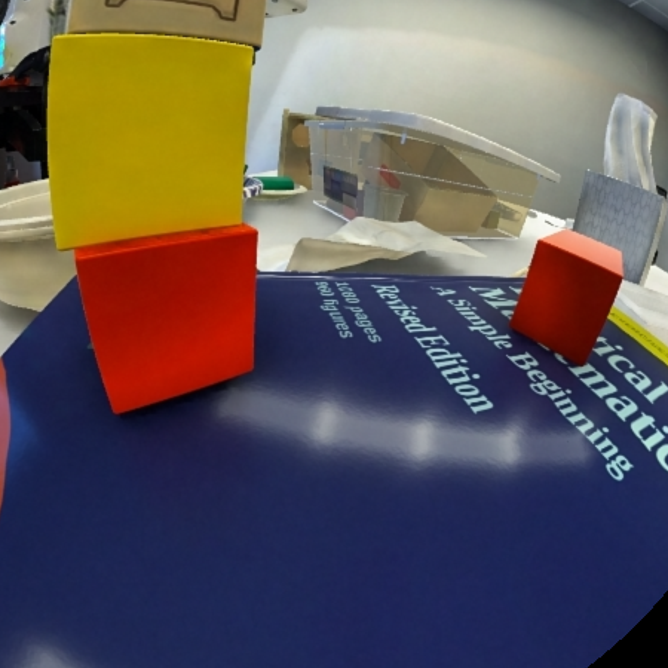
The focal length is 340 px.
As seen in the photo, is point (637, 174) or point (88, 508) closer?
point (88, 508)

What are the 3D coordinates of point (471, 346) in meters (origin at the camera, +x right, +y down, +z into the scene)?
(0.039, 0.005, 0.091)

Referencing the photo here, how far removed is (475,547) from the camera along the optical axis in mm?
41

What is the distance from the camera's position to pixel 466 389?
0.074m

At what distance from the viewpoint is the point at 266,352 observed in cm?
7.7

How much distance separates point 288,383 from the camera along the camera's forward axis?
0.227 feet

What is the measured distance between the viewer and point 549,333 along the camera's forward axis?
0.091 meters

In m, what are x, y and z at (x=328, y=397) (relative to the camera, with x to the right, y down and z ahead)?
(-0.001, 0.013, 0.068)

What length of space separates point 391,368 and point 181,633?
6.6 centimetres

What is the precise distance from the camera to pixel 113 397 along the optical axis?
0.047 metres

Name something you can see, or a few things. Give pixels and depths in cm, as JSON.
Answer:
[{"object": "red cube", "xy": [152, 297], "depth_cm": 4.4}, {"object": "white napkin", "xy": [395, 244], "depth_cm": 25.5}, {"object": "yellow block", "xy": [110, 109], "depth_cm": 2.8}, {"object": "red block", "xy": [584, 269], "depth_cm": 7.7}]

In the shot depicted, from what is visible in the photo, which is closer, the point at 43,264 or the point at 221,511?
the point at 221,511

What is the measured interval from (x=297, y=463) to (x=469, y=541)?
3.0cm

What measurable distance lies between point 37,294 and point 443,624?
0.578ft

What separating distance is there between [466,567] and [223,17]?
86 mm

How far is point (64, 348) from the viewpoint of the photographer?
0.061 m

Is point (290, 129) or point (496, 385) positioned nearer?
point (496, 385)

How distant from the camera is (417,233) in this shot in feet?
0.926
